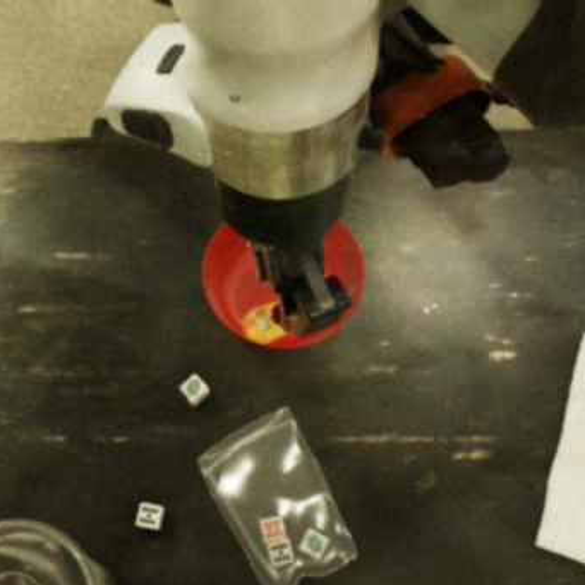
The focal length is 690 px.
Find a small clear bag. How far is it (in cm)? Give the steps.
Location: (253, 484)
Edge pixels: (238, 430), (318, 576)
Apparent size = √((318 - 238)² + (576 - 430)²) = 166 px
True size ≈ 11.3 cm
Distance = focal length · true size / apparent size = 690 · 11.3 / 166 = 47.0 cm
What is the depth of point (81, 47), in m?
1.136
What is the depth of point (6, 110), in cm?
109.5
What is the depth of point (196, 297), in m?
0.557
